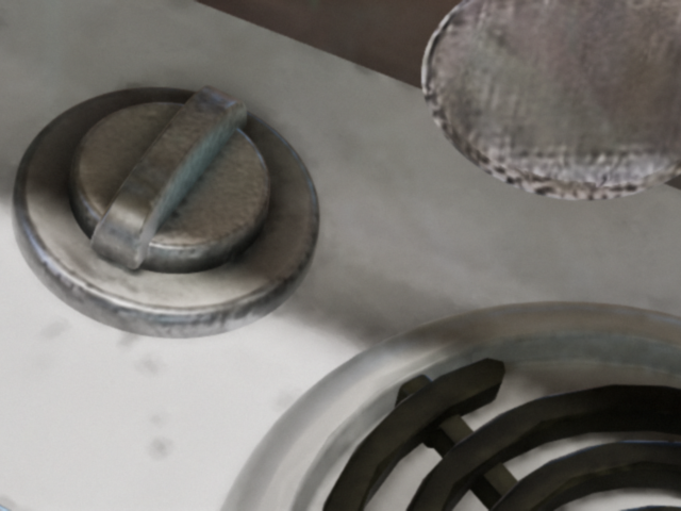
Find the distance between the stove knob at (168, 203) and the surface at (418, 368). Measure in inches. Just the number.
2.0
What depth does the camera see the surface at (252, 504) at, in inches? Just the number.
13.9
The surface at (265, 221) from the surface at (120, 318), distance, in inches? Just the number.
1.3
